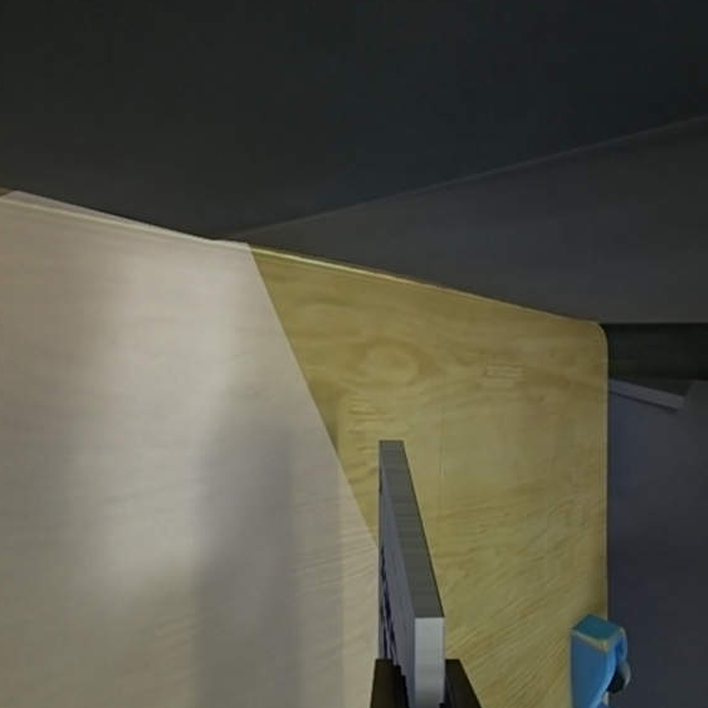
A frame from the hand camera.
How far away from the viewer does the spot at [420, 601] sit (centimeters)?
Its depth is about 12.6 centimeters.
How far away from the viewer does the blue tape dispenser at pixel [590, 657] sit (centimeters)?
Its depth is about 54.1 centimeters.
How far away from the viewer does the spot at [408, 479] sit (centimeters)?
Its depth is about 20.7 centimeters.
